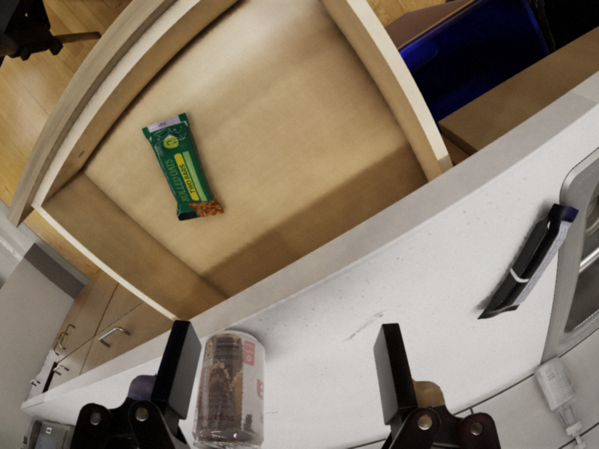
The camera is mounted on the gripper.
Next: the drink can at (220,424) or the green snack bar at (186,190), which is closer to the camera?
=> drink can
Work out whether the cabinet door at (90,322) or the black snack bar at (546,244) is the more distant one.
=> cabinet door
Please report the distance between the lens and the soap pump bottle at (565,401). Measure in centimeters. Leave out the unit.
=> 34
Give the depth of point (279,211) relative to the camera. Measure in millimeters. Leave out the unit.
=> 362
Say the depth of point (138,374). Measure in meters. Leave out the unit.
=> 0.31
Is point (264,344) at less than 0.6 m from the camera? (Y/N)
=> Y
